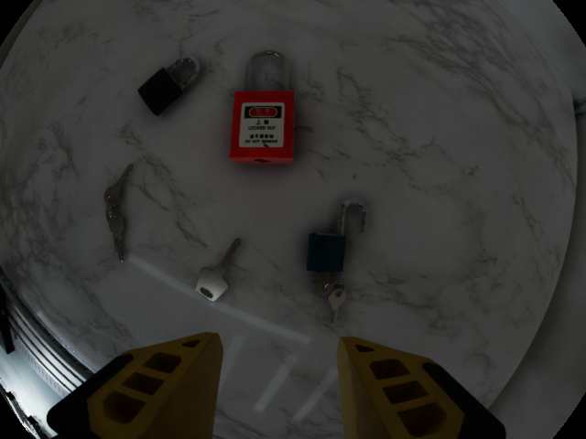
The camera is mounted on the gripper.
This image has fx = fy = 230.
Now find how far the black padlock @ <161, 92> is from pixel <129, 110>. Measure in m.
0.042
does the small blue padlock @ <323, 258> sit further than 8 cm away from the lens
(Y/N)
Y
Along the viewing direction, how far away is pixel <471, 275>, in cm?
16.6
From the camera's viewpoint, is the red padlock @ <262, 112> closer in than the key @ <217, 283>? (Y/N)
Y
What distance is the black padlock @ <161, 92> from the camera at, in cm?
13.7
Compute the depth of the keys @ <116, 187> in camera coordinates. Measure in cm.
14.8
